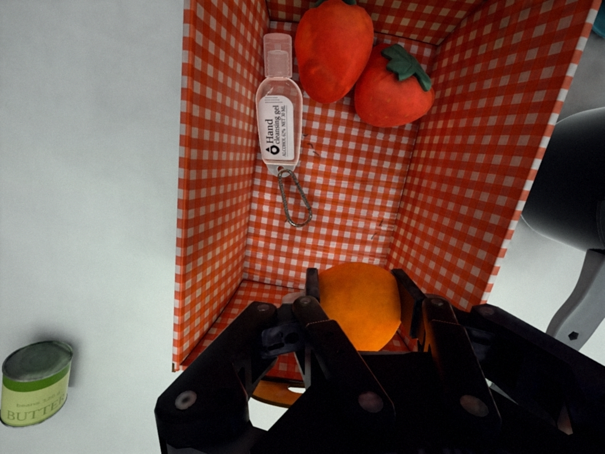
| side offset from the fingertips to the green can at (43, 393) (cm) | left by 26.7 |
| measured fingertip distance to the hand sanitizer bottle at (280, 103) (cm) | 13.0 |
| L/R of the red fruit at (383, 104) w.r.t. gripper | right |
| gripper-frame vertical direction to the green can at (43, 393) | down |
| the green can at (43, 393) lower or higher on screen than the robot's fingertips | lower |
